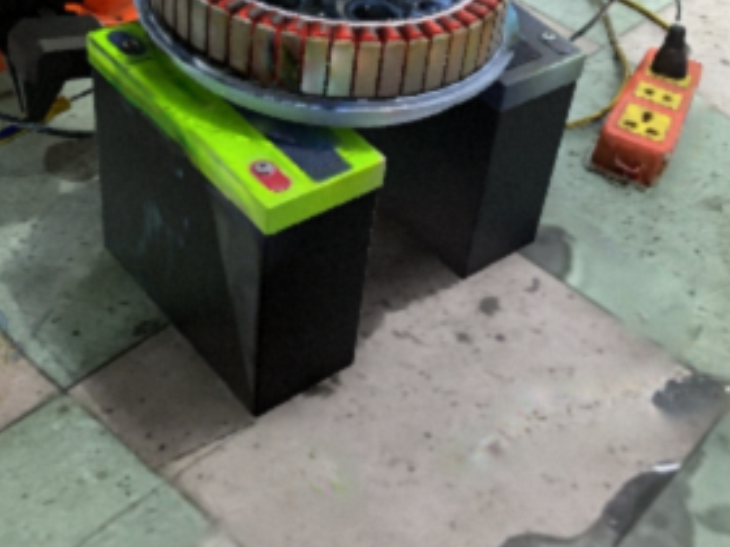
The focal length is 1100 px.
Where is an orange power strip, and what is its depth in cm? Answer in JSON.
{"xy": [642, 115], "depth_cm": 91.4}
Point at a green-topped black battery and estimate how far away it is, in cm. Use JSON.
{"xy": [275, 204], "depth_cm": 55.3}
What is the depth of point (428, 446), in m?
0.665
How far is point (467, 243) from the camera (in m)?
0.757
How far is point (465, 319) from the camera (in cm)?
75.1
